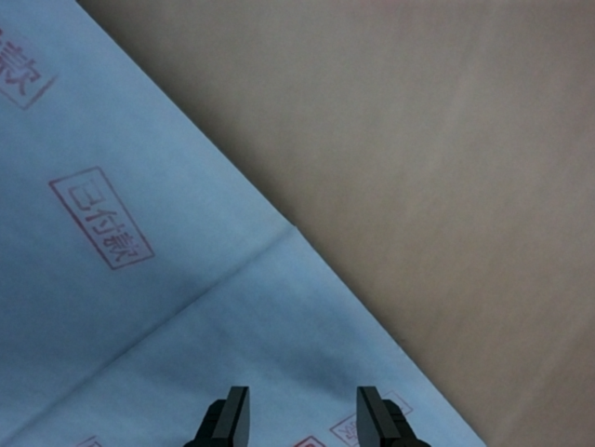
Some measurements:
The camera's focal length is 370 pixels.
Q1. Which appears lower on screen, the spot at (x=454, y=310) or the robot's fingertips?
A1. In the picture, the robot's fingertips appear lower than the spot at (x=454, y=310).

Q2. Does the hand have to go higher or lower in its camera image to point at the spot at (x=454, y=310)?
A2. Up, in its own frame.

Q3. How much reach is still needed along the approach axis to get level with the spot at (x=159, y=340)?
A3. 0.010 m in the pointing direction.

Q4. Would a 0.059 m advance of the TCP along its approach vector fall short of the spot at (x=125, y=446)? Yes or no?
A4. No

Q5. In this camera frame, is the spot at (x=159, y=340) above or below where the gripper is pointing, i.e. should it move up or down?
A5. Go up.

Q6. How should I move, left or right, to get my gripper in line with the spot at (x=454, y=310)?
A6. It's right for the spot at (x=454, y=310).

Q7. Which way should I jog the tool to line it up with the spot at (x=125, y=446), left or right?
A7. I'd say left.

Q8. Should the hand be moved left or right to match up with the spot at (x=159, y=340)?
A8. Pretty sure it's left.

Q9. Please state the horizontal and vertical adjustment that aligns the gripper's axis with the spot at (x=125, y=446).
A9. It's 0.083 m to the left and 0.032 m down.

